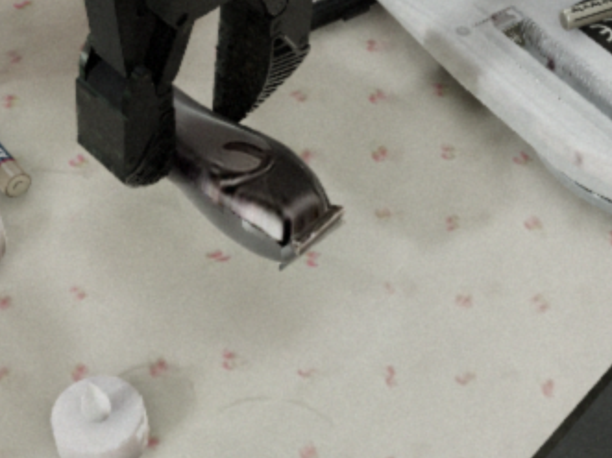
the grey hair clipper at x=263, y=202 distance from lens:
580 mm
the surface at x=244, y=379 depth estimate:
622 mm
the surface at x=296, y=325 range from camera:
640 mm
